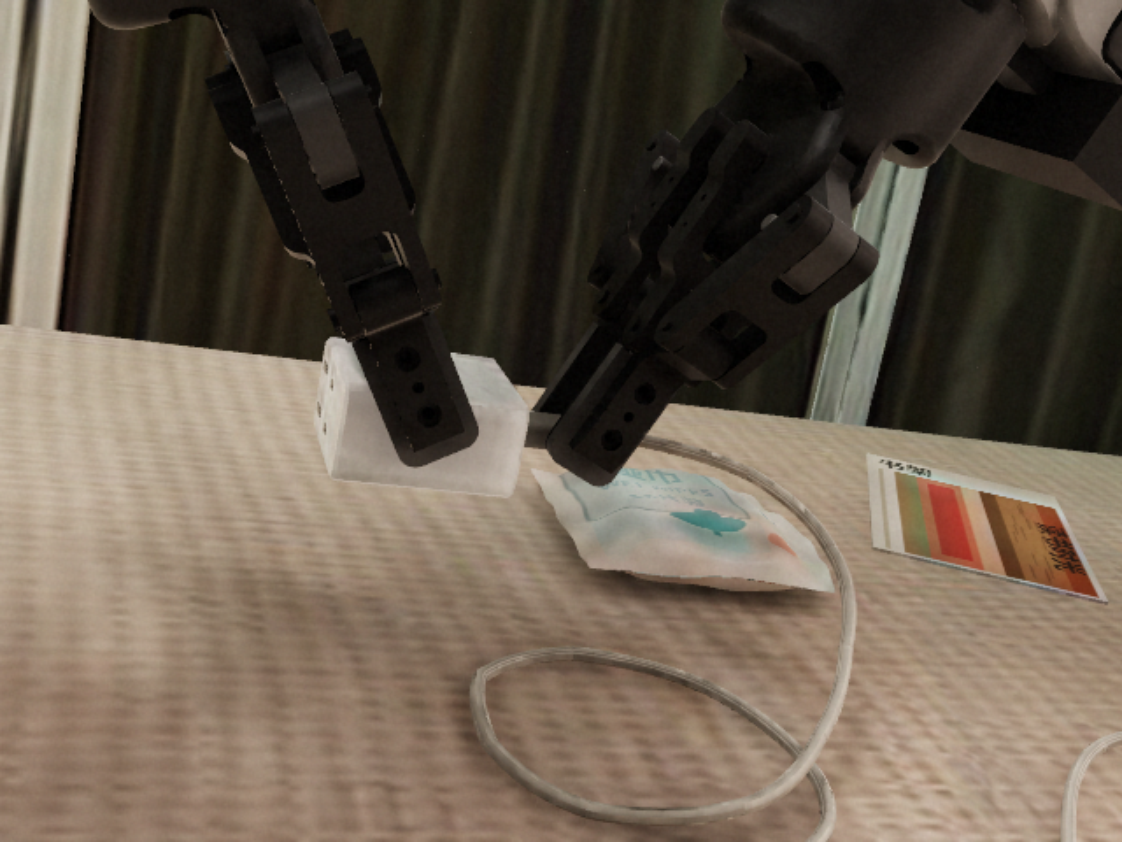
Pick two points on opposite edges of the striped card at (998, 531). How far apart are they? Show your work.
Physical size ≈ 9.3 cm
Endpoints: (869, 501), (1083, 551)
Apparent size = sqrt((1083 - 869)^2 + (551 - 501)^2) = 220 px
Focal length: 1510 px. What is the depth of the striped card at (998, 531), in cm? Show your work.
Distance from the camera = focal length * physical size / apparent size = 1510 * 9.3 / 220 = 63.8 cm
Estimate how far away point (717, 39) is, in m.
0.815
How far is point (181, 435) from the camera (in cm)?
54.6
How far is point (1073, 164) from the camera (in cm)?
41.2
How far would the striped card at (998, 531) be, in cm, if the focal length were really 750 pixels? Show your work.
Distance from the camera = focal length * physical size / apparent size = 750 * 9.3 / 220 = 31.7 cm
